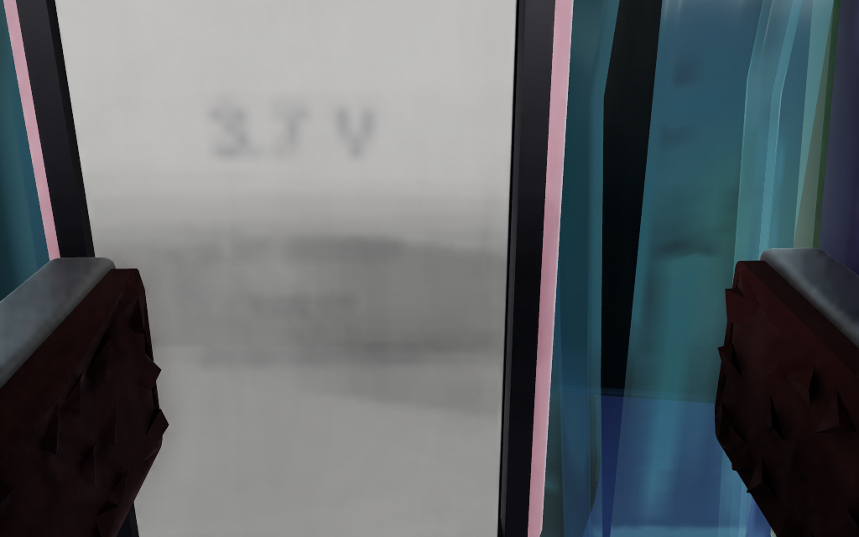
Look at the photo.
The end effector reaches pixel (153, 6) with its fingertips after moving 2.5 cm left, 2.7 cm up and 1.5 cm forward.
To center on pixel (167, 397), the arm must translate left.
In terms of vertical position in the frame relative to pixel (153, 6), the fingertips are further down.
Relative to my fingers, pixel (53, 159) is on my left.
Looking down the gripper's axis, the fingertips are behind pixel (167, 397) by 1.6 cm.
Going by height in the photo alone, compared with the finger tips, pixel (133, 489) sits lower.
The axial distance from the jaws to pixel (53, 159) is 1.6 cm.
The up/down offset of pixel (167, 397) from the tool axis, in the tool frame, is 1.3 cm down.
